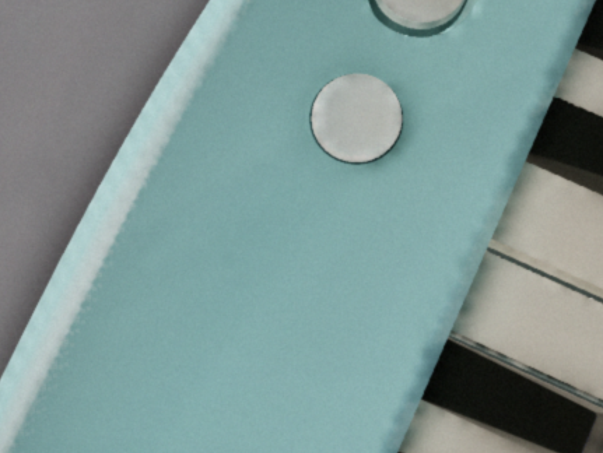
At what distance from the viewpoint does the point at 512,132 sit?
0.109m

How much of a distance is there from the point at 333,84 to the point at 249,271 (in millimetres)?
23

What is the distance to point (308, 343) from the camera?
0.105 meters

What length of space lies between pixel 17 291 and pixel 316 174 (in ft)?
0.162

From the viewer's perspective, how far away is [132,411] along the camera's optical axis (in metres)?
0.103

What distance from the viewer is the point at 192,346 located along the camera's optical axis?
0.104 metres

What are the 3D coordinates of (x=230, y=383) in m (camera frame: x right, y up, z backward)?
(-0.008, -0.017, -0.104)

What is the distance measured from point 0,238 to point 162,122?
38 mm

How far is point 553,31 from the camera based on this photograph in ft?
0.364

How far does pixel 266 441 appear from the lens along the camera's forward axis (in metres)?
0.103

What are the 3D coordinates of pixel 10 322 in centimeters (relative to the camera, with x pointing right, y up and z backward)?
(-4.0, -1.3, -13.0)

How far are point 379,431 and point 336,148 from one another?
0.031 meters

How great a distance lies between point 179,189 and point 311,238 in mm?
16

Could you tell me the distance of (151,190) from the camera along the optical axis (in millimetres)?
107

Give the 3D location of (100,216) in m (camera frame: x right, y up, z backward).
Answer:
(-0.023, 0.001, -0.107)

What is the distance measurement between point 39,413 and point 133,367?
0.45 inches

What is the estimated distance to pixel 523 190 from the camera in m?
0.111

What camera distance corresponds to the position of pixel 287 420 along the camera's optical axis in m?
0.103
